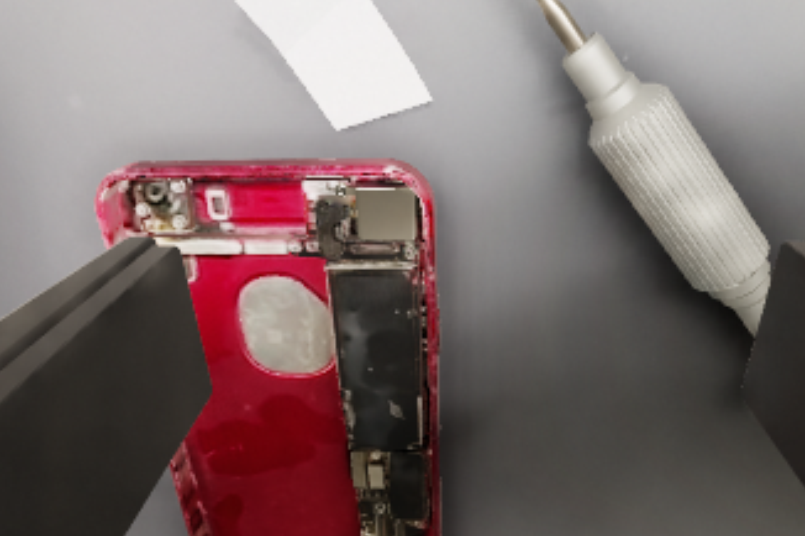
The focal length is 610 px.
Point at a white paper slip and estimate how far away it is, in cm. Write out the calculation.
Pixel: (359, 55)
Edges: (297, 76), (378, 12)
Span in pixels = sqrt((378 - 297)^2 + (76 - 12)^2) = 103 px
Physical span: about 1.8 cm
Depth = focal length * physical span / span in pixels = 610 * 1.8 / 103 = 10.7 cm
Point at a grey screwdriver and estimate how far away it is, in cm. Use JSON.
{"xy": [655, 161], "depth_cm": 10.0}
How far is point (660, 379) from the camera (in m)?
0.138
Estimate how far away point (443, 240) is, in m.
0.125
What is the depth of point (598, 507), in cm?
15.8
